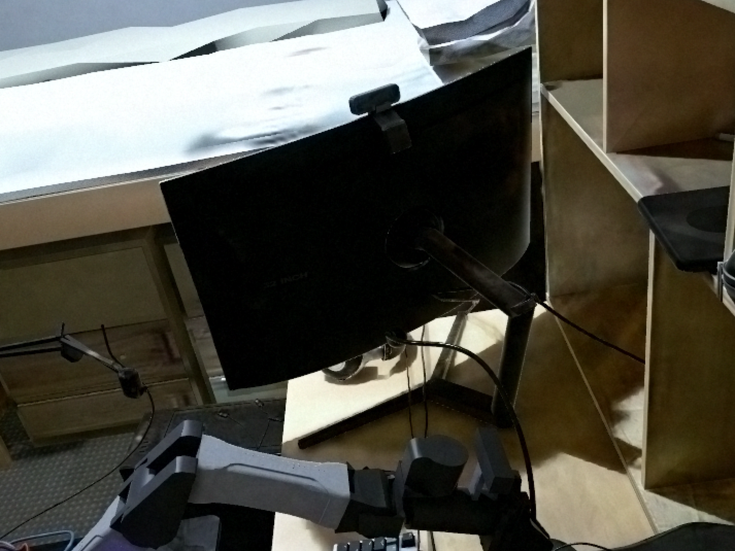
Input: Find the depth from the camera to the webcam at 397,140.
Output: around 121 cm
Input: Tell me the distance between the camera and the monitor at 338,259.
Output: around 124 cm
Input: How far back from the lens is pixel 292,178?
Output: around 117 cm
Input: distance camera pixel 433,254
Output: around 125 cm
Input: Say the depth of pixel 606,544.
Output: around 108 cm
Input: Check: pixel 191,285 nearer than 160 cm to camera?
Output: no
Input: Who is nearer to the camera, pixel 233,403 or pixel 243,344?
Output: pixel 243,344
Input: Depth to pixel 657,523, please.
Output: around 107 cm
